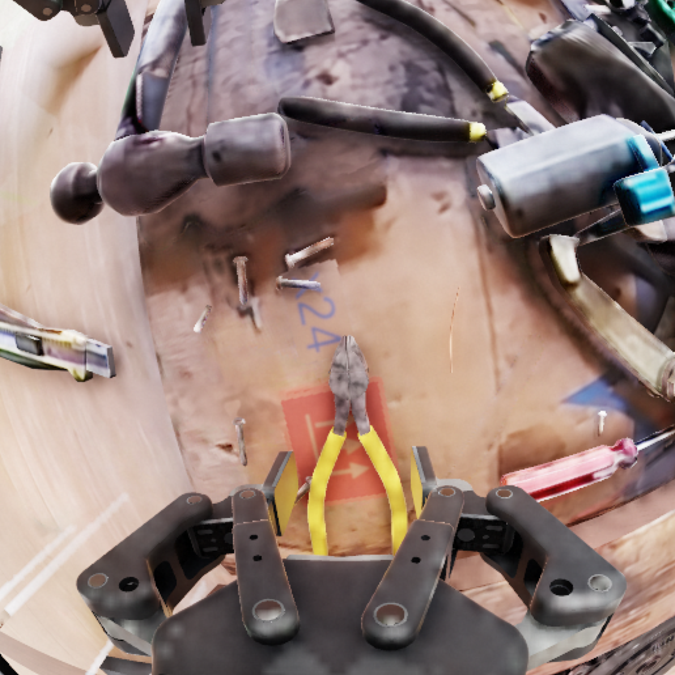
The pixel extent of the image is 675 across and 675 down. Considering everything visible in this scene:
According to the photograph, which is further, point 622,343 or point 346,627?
point 622,343

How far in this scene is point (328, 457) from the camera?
0.159m

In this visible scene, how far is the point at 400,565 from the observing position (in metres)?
0.070

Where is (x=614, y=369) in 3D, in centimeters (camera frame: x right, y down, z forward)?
(14.9, 1.6, 15.2)

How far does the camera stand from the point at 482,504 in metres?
0.103

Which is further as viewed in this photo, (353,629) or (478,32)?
(478,32)

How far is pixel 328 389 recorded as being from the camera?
16.6cm

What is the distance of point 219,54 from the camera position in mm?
148

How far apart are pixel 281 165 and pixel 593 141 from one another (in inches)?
4.87

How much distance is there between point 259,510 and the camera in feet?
0.337

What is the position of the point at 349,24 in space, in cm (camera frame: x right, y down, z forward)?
(0.3, -16.8, 14.0)

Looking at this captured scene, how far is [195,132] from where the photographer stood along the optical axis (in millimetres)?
155

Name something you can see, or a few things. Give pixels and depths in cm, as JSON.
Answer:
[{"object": "yellow black utility knife", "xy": [81, 357], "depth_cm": 17.4}, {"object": "black handled pliers", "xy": [349, 113], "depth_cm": 13.5}, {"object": "grey small motor", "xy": [540, 165], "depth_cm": 10.5}, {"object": "ball peen hammer", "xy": [127, 182], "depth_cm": 12.1}, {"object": "red screwdriver", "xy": [577, 467], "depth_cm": 14.5}]

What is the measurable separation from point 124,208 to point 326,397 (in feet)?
0.418

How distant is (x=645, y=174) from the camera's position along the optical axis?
8.0cm

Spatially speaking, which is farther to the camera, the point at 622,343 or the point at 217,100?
the point at 217,100

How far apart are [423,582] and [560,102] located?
0.675 feet

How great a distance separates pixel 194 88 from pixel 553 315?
223mm
